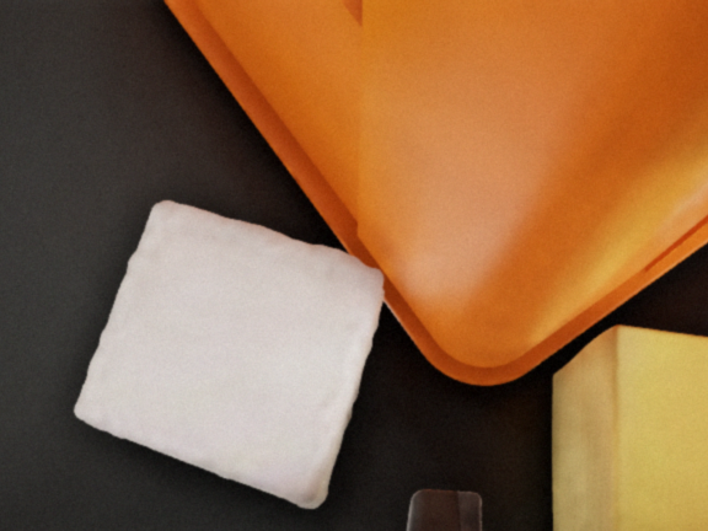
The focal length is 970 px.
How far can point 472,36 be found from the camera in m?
0.065

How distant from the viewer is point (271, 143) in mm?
151

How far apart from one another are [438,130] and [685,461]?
0.185 ft

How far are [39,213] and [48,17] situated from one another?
35mm

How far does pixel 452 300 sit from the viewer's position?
0.386ft

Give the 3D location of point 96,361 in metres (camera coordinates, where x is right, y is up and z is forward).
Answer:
(-0.033, -0.012, 0.125)

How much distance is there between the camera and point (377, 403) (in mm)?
150

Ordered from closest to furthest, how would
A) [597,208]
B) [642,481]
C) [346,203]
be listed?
[597,208] < [642,481] < [346,203]

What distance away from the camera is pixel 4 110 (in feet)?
0.531

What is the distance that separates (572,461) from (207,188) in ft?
0.234

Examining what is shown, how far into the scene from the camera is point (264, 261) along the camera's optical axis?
5.05 inches

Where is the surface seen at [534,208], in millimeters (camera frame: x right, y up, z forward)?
(14, 4, 77)

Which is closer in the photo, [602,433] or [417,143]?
[417,143]

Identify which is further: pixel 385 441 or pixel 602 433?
pixel 385 441

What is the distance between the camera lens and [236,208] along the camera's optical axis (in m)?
0.158

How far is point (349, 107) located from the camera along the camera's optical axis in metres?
0.110

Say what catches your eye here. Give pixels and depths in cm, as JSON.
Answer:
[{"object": "white block", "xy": [267, 358], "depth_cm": 12.5}]

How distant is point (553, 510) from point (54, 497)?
2.95 inches
